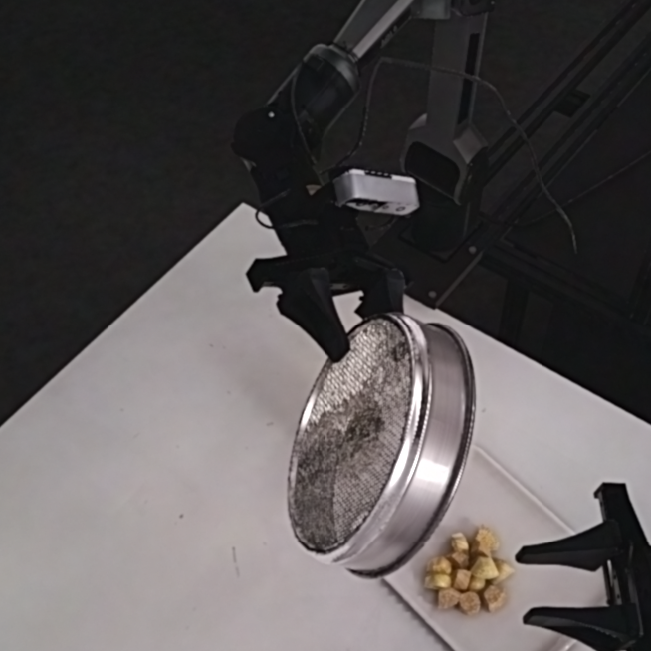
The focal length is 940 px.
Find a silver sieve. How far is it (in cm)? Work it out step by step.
Pixel: (444, 363)
Edges: (341, 566), (422, 321)
Apparent size = sqrt((422 - 341)^2 + (566 - 321)^2) = 258 px
Physical size ≈ 18.7 cm
Distance = focal length * physical size / apparent size = 940 * 18.7 / 258 = 68.1 cm
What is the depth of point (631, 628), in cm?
65.5
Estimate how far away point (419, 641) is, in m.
0.996
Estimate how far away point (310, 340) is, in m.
1.202
